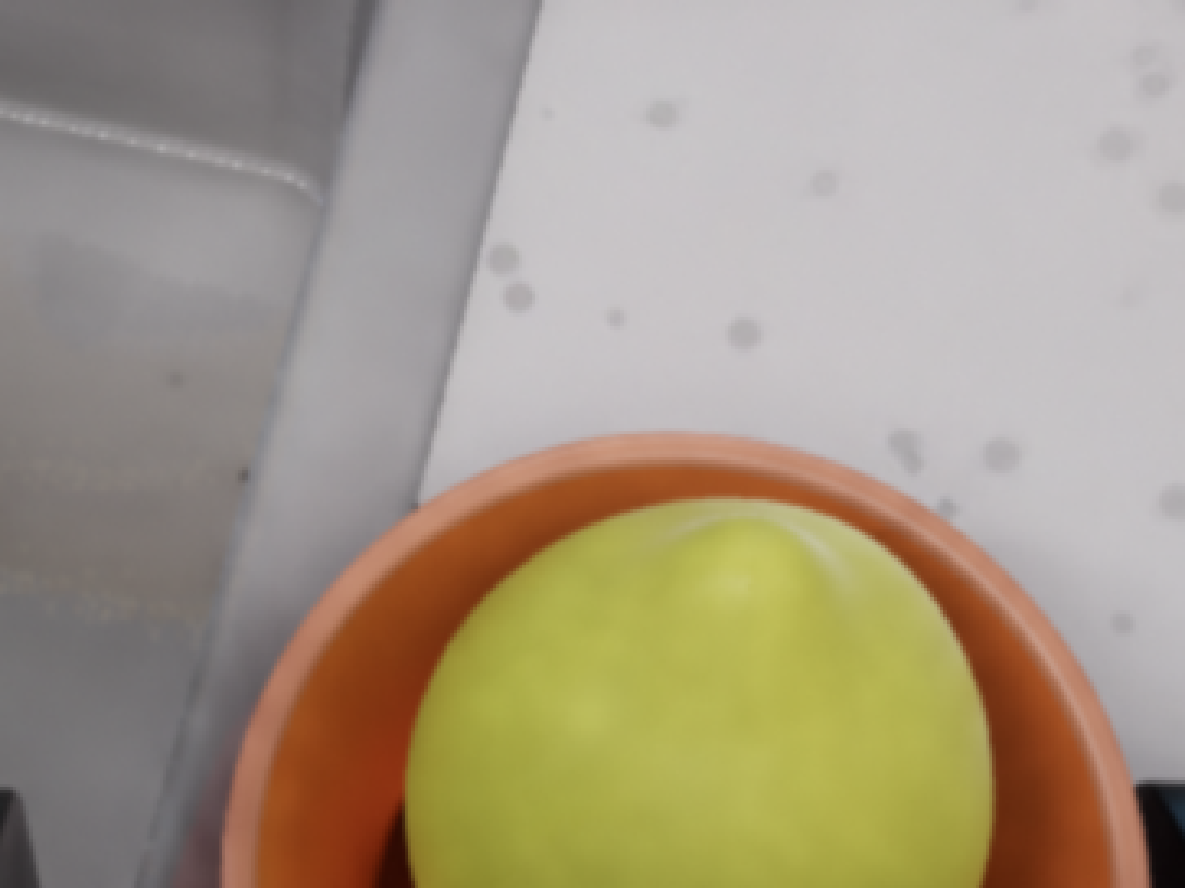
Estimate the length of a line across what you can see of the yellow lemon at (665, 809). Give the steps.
Physical span ~ 3.5 cm
Opposite edges: (404, 809), (991, 809)
Apparent span = 991 - 404 = 587 px
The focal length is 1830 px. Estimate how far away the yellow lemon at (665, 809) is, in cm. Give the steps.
Depth = focal length * physical span / apparent span = 1830 * 3.5 / 587 = 10.9 cm
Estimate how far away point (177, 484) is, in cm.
23.2
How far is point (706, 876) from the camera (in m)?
0.101
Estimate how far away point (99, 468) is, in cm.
23.3
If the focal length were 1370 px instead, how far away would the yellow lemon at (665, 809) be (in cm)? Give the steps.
Depth = focal length * physical span / apparent span = 1370 * 3.5 / 587 = 8.2 cm
